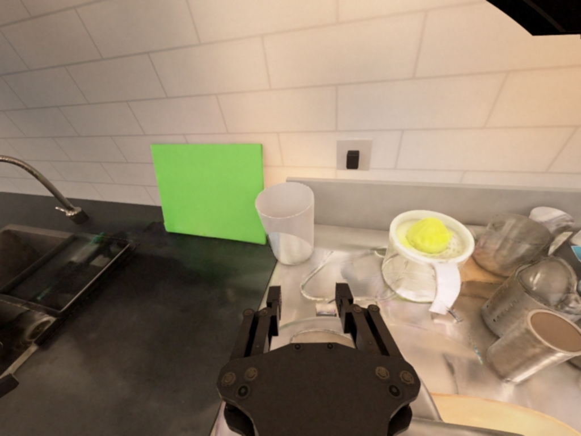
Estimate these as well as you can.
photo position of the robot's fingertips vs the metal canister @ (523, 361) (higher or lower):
Higher
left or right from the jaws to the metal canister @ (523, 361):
Right
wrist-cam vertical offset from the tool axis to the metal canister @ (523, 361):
Down: 224 millimeters
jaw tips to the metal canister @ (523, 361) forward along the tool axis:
110 millimeters
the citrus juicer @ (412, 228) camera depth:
486 millimeters
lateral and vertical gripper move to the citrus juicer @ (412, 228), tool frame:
Right: 244 millimeters and down: 88 millimeters
